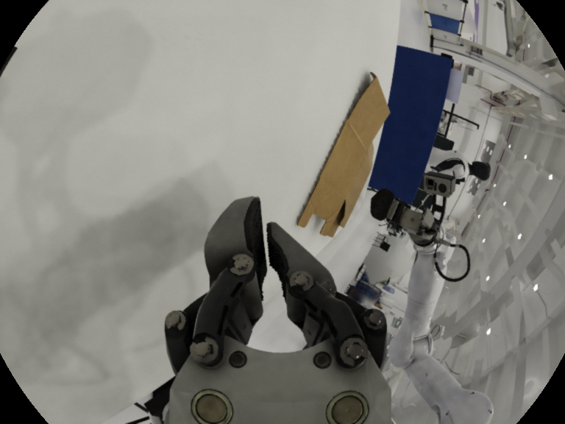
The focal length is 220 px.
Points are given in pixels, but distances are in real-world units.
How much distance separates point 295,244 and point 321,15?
0.602ft

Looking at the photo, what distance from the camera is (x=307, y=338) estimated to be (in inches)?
3.34

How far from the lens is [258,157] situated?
0.153 m

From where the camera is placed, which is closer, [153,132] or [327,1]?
[153,132]

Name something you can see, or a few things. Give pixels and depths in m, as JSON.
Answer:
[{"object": "brown flattened carton", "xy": [356, 152], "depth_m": 0.274}]

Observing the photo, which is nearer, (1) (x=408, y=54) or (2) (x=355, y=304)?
(2) (x=355, y=304)

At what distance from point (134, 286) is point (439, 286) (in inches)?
23.32

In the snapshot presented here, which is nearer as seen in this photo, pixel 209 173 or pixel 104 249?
pixel 104 249

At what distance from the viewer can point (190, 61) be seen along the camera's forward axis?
81 mm

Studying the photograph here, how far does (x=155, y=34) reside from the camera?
61 millimetres

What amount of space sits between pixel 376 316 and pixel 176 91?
0.131 meters

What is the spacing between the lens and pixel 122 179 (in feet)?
0.269

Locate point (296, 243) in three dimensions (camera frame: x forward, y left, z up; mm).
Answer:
(104, -7, -15)

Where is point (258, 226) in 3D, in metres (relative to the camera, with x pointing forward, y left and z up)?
(0.101, 0.011, -0.007)

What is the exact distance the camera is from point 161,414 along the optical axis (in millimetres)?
222

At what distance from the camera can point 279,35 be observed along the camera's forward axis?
0.368 feet

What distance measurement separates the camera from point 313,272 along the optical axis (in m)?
0.091

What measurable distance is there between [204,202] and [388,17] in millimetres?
388
